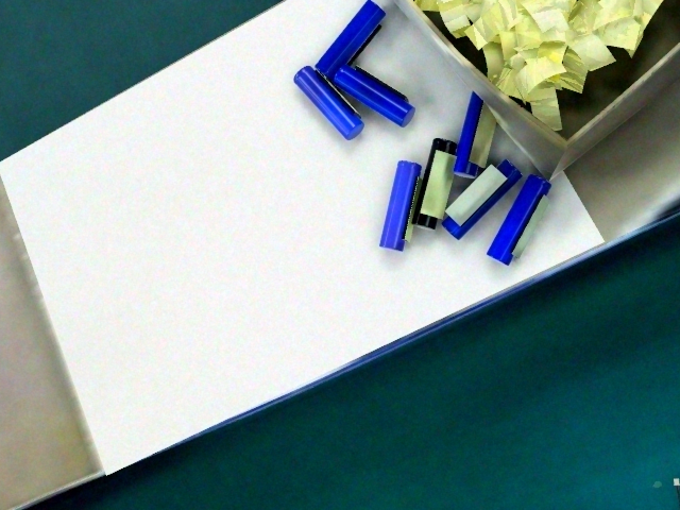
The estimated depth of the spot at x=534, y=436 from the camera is 70.7 cm.
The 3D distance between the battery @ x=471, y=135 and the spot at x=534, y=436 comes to 22.6 cm.
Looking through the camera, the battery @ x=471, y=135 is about 71.9 cm away.
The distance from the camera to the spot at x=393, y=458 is 73.4 cm.
